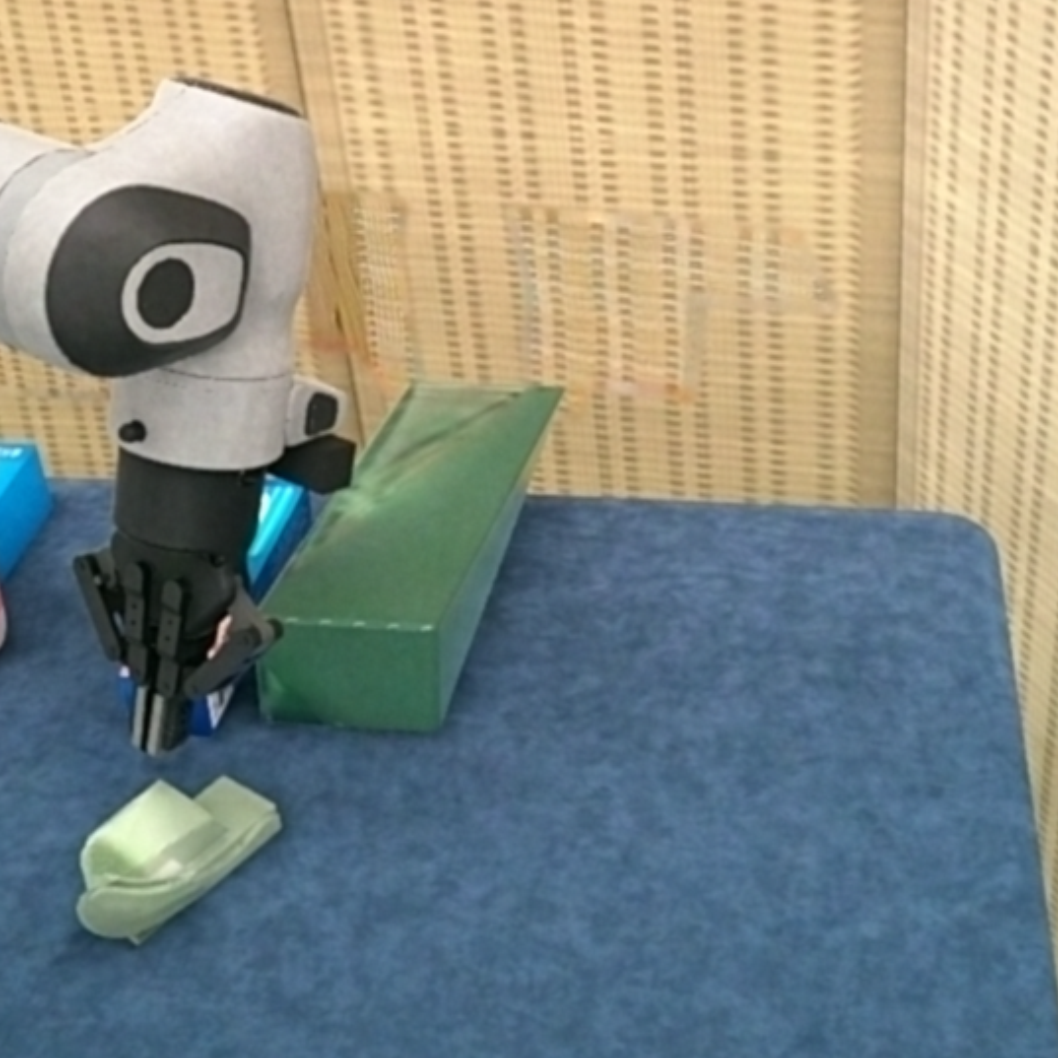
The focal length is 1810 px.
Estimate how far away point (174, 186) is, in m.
0.793
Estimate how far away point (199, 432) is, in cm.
86.5
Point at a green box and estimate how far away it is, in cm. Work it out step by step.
Position in the image: (432, 483)
Edge pixels: (317, 518), (492, 583)
Size in the image = sqrt((492 - 317)**2 + (583 - 518)**2) = 187 px
True size ~ 11.6 cm
Distance = focal length * true size / size in the image = 1810 * 11.6 / 187 = 112.3 cm
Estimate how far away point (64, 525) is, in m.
1.278
